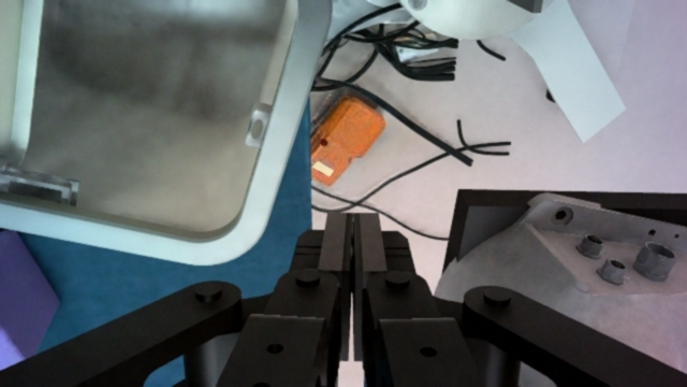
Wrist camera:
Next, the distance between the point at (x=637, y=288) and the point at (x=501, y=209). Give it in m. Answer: 0.101
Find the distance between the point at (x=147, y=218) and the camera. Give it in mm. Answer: 266
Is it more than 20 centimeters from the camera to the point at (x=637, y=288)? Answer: Yes
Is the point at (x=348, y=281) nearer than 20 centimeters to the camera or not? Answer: Yes
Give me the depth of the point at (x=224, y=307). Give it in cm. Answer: 10.6
